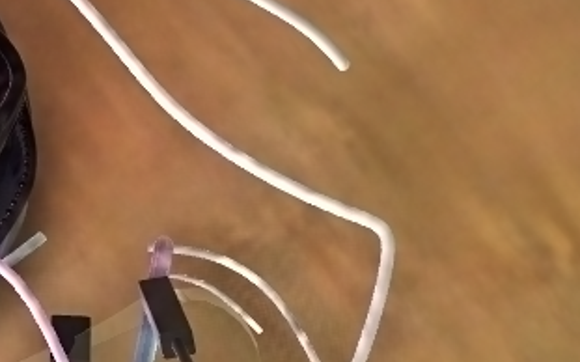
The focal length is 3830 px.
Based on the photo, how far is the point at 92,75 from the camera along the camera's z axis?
1.00 metres

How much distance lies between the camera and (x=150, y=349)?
889 millimetres

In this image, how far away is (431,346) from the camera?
954 mm

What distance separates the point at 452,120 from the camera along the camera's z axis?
3.241 ft

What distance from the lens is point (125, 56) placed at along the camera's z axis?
93.9 centimetres

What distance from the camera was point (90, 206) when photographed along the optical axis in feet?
3.20

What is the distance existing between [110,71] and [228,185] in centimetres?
4.7

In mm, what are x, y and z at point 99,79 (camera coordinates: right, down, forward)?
(-49, -26, 996)

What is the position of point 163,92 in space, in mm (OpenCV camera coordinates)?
(-31, -22, 935)

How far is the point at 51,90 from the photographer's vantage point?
3.264 ft

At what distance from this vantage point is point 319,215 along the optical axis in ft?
3.19

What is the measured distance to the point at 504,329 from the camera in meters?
0.96

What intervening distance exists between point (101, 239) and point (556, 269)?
0.378 feet

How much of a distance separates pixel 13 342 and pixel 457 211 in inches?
4.63

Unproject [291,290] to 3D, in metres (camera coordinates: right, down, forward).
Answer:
(0.000, 0.027, 0.963)

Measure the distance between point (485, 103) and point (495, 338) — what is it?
69mm
